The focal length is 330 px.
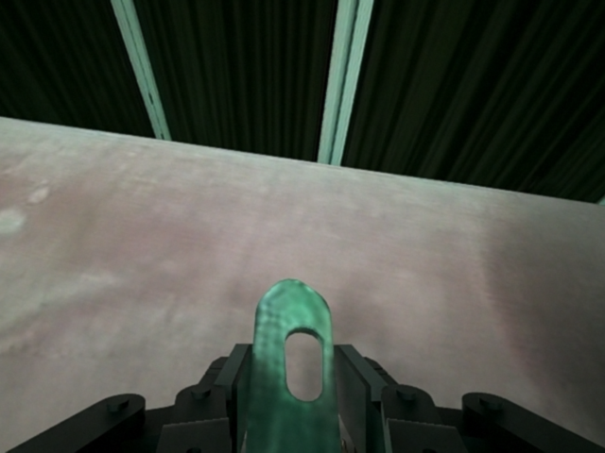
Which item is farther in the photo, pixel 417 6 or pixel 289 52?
pixel 289 52

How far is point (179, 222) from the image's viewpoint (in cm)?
23.7

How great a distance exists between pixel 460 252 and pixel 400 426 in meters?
0.198

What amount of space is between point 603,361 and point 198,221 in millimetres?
261

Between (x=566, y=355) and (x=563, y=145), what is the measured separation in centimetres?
59.4

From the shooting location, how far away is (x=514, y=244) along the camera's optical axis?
24.4 centimetres

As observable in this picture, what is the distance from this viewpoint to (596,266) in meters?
0.236

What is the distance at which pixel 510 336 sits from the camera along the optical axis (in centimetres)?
19.9

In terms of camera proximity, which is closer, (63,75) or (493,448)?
(493,448)

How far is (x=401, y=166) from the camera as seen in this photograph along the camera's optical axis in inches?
31.01

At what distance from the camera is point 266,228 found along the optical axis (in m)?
0.238

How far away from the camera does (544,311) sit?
0.691 feet

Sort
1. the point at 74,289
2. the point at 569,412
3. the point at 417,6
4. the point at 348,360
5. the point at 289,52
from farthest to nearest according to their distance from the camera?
the point at 289,52 > the point at 417,6 > the point at 74,289 > the point at 569,412 > the point at 348,360

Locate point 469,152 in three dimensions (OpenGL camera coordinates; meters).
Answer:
(0.344, 0.154, -0.704)

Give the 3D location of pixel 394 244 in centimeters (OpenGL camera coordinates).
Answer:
(6.4, -1.3, -23.7)

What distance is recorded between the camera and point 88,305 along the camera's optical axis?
0.191m

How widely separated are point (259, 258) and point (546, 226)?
21.6 cm

